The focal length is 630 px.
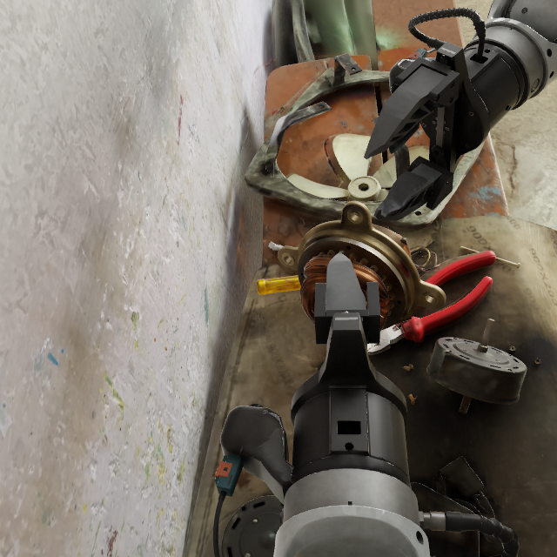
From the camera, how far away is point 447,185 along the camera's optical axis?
58.3cm

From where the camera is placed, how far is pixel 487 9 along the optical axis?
71.48 inches

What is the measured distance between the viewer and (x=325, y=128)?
0.958 m

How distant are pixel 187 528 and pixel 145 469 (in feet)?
0.415

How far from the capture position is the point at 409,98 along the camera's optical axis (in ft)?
1.596

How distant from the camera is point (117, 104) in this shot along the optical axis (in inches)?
22.47

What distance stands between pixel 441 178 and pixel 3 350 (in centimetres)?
39.7

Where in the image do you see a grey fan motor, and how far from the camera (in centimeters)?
(461, 372), 60.4 centimeters

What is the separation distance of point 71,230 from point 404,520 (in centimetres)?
31.6

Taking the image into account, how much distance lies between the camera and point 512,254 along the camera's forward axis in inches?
29.99

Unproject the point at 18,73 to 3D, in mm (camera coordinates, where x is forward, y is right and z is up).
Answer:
(424, -176, 139)

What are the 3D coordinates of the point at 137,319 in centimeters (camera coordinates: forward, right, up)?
(57.6, -13.0, -3.8)

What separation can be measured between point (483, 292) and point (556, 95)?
107.0 cm

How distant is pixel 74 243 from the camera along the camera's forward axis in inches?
18.82

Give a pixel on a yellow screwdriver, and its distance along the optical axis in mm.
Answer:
(270, 288), 764 mm

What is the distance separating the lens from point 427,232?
0.790 meters

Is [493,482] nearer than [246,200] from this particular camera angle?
Yes

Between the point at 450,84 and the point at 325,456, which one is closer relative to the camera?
the point at 325,456

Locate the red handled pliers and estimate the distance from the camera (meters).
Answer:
(393, 332), 0.713 meters

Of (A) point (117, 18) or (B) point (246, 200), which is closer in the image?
(A) point (117, 18)
